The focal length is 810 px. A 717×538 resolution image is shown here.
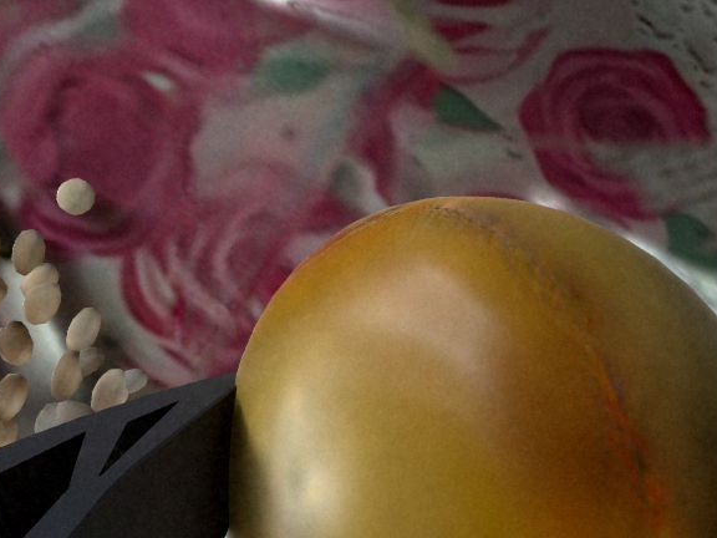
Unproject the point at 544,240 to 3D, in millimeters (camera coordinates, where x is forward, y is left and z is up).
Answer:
(83, -19, 3)

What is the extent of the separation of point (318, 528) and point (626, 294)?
0.136ft

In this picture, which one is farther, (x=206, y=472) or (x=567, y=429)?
(x=206, y=472)

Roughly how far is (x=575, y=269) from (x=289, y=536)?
0.044 m

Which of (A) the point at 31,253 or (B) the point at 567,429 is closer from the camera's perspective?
(B) the point at 567,429

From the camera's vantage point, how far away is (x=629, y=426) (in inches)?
2.79

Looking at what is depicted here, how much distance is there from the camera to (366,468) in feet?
0.280

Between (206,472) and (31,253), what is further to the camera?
(31,253)

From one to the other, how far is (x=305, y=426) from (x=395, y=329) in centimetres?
1.6

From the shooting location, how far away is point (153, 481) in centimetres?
8.5

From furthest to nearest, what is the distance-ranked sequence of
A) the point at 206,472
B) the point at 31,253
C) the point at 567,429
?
the point at 31,253 → the point at 206,472 → the point at 567,429

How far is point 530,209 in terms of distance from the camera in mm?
89

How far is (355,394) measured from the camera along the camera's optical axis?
8.6cm

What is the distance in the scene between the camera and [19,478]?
85 millimetres

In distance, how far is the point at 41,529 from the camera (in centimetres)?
7.3

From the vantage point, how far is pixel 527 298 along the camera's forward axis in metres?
0.078

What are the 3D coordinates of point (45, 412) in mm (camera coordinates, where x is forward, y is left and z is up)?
(152, 55, -25)

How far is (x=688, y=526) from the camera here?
0.069m

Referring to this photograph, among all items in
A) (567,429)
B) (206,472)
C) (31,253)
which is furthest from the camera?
(31,253)

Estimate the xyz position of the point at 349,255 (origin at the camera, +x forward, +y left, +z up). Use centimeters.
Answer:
(9.4, 0.1, 0.2)
